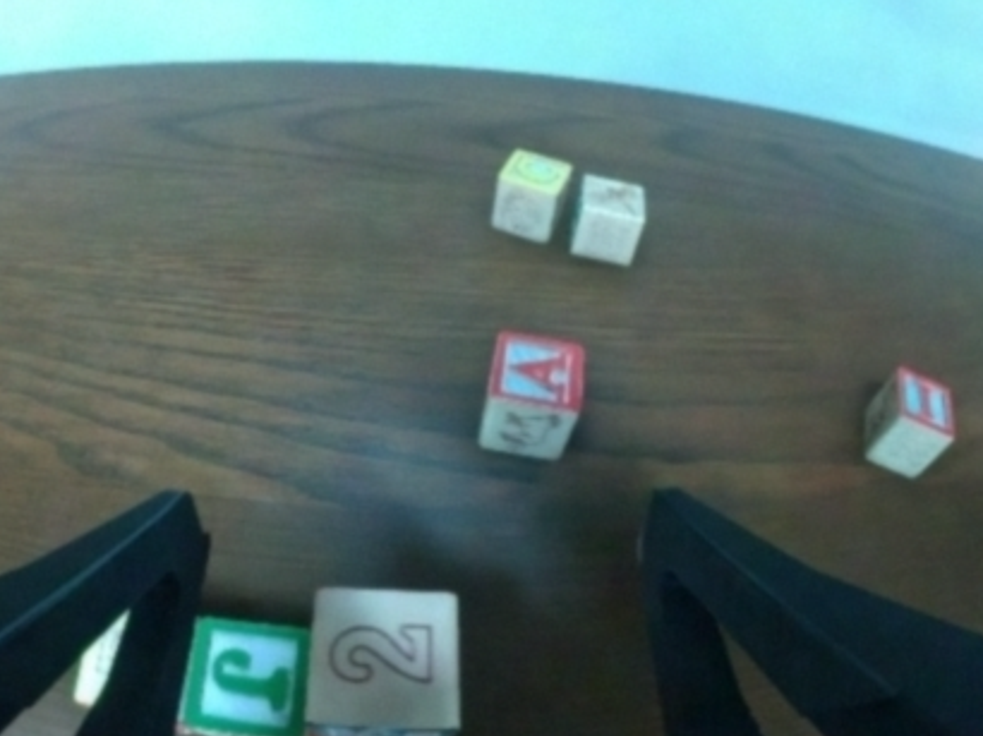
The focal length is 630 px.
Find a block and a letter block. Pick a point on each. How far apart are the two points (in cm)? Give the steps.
Block: at (533, 200), depth: about 28.9 cm
Letter block: at (528, 379), depth: about 20.3 cm
Difference in the image plane: about 7.4 cm
Depth difference = 28.9 - 20.3 = 8.6 cm
Straight-line distance = sqrt(difference in the image plane^2 + depth difference^2) = sqrt(7.4^2 + 8.6^2) = 11.3 cm
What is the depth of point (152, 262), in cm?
28.0
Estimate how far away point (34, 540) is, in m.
0.18
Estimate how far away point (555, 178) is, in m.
0.29
